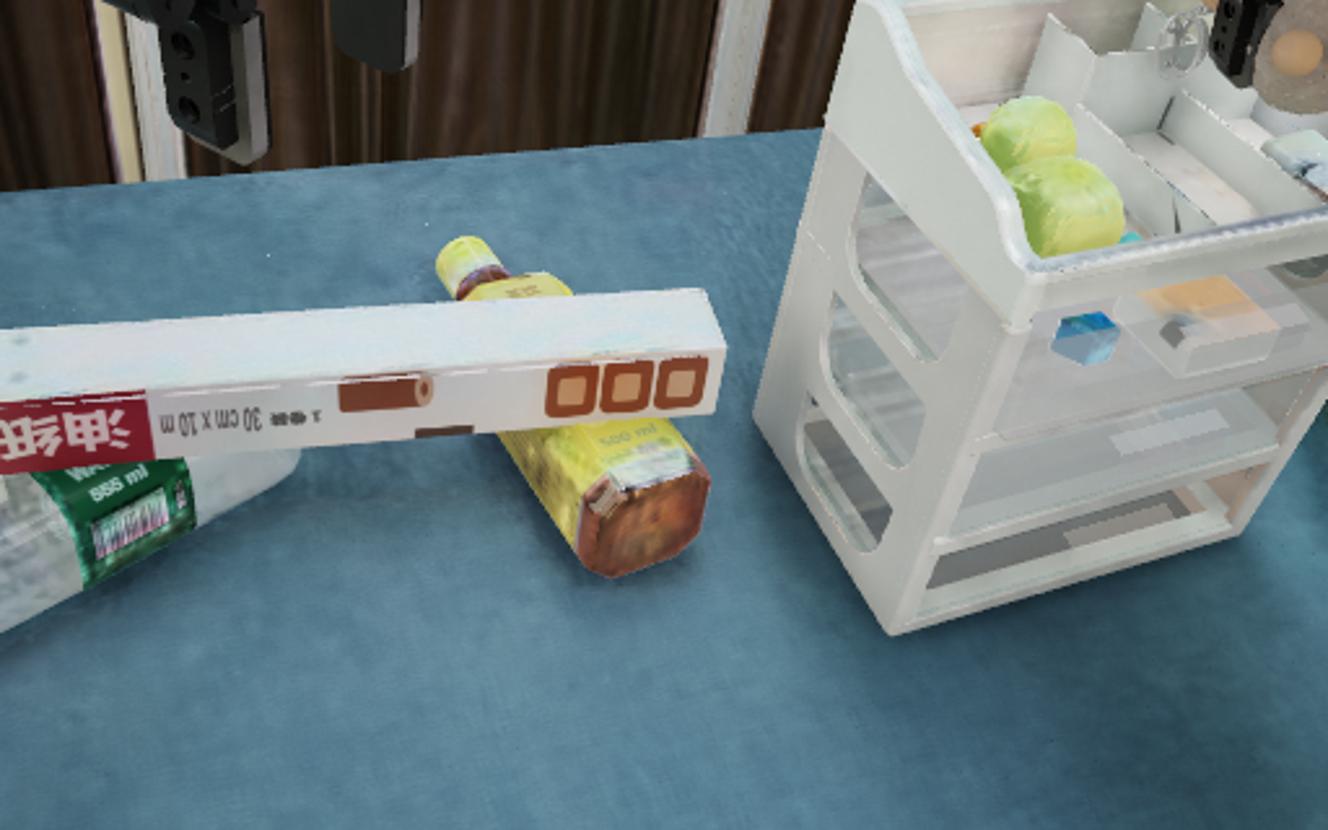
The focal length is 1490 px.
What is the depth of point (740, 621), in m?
0.683
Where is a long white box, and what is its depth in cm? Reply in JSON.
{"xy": [185, 413], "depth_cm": 61.4}
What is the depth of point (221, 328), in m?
0.631
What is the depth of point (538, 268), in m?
0.850
